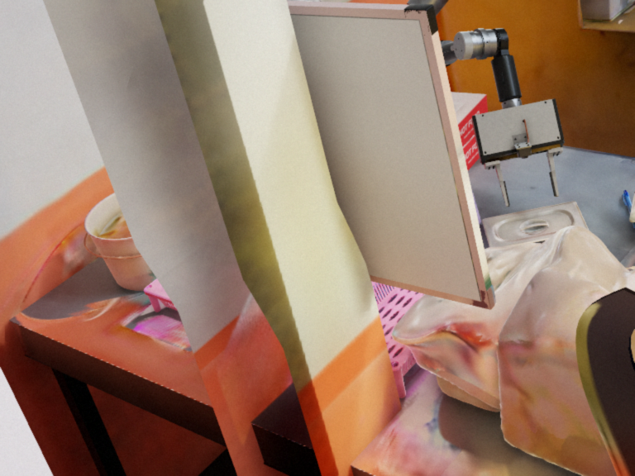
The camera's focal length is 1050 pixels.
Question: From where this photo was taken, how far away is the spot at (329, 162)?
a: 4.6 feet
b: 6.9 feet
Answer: a

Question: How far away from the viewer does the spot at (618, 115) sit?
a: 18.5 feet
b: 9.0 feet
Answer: b

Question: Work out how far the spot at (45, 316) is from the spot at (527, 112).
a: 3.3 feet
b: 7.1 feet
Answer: a

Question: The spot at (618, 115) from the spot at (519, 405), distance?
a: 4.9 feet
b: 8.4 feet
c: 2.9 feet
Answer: a

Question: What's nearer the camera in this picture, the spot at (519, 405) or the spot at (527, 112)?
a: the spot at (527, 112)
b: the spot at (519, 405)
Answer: b

